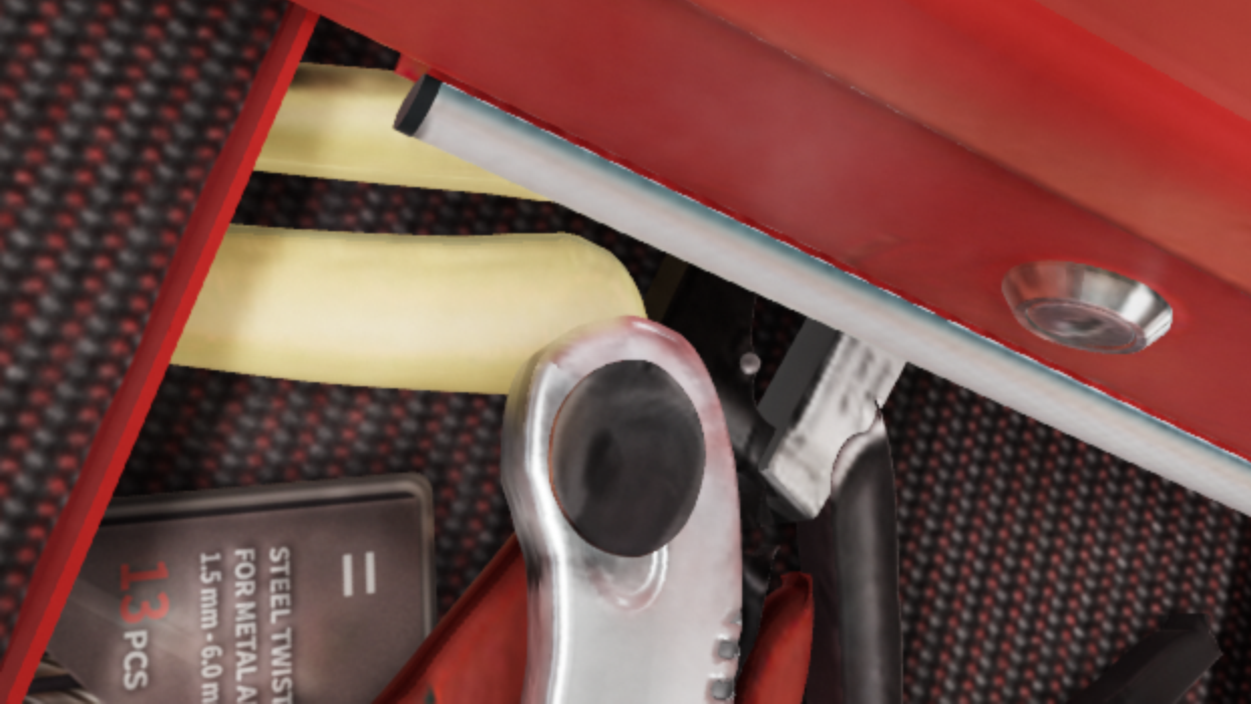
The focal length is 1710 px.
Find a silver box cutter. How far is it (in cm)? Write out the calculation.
Pixel: (660, 574)
Opposite edges: (511, 516), (739, 507)
Apparent span = sqrt((739 - 511)^2 + (516 - 507)^2) = 228 px
Actual span: about 3.5 cm
Distance = focal length * actual span / apparent span = 1710 * 3.5 / 228 = 26.2 cm
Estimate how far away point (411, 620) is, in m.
0.26
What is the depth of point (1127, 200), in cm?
18.3
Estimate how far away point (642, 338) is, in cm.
25.8
